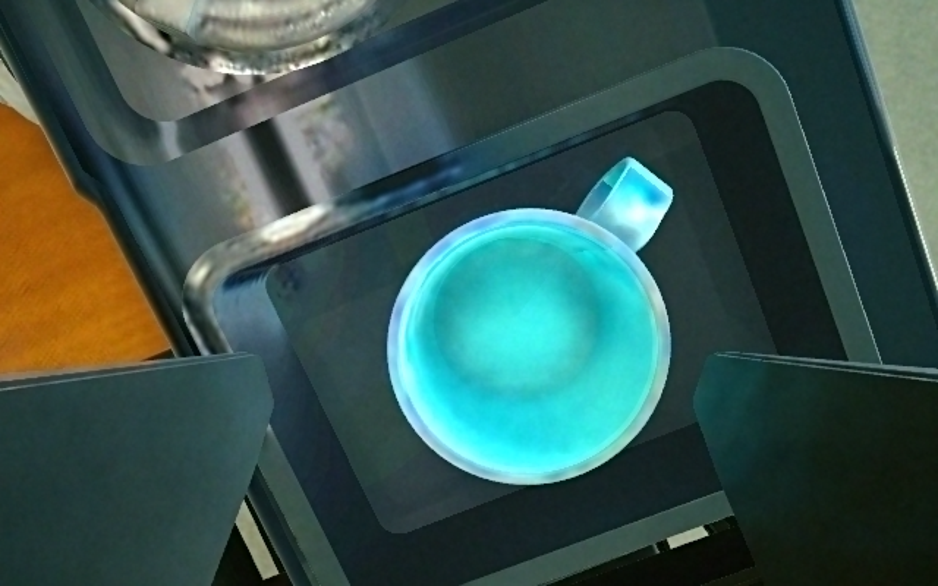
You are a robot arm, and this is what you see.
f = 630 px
Operator: Looking at the fingertips, which is closer: the turquoise cup at x=560, y=393 or the spot at x=65, y=81?
Robot: the turquoise cup at x=560, y=393
Operator: tcp to the spot at x=601, y=148 along the approach axis, how far
In inches, please.
Robot: 3.5 inches
Operator: How distant is the spot at x=755, y=95 from the gripper fingertips? In inches, please.
Robot: 3.5 inches
Operator: Give me the side offset to the spot at x=601, y=148, measured from the fingertips. In inches, please.
Robot: right: 1.3 inches
